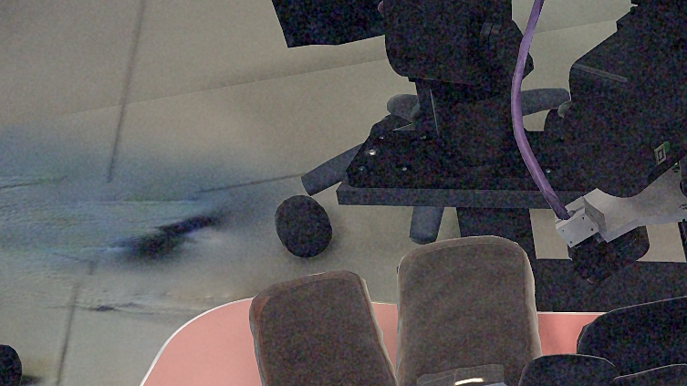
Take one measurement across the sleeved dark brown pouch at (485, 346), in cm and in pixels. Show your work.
Real size ≈ 8.6 cm
Endpoints: (396, 350), (540, 345)
Apparent size = √((540 - 396)² + (350 - 345)²) = 144 px
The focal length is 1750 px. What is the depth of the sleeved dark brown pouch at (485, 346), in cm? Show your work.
Depth = focal length × real size / apparent size = 1750 × 8.6 / 144 = 104.5 cm
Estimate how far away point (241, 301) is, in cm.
120.7
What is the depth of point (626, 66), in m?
0.866
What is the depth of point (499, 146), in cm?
125.0
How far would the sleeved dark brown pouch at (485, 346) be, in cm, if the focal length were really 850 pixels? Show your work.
Depth = focal length × real size / apparent size = 850 × 8.6 / 144 = 50.8 cm
